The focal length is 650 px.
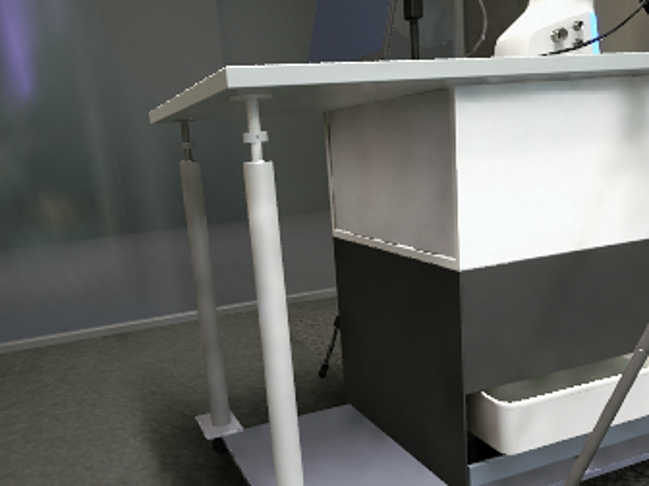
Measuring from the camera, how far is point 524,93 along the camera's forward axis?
0.952 metres

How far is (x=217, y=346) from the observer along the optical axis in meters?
1.291

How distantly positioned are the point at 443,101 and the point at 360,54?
0.160 m

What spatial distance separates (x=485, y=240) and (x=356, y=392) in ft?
1.816

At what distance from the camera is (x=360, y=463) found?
3.760 ft

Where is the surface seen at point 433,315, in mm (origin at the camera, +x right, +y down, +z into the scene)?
(174, 117, 1028)

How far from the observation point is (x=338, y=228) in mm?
1363

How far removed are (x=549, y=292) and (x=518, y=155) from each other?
22.2 centimetres

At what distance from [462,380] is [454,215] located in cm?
25.2

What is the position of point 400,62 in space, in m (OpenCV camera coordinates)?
(0.093, -0.217, 0.805)

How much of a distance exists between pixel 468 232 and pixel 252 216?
325 millimetres

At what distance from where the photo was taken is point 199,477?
50.04 inches

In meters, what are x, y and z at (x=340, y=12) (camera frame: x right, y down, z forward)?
(0.028, -0.382, 1.114)

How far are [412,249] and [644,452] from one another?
54.8 cm

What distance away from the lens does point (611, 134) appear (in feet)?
3.353

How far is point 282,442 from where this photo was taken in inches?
33.85

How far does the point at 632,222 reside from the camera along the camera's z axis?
1.062m

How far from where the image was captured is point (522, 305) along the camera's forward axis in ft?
3.265
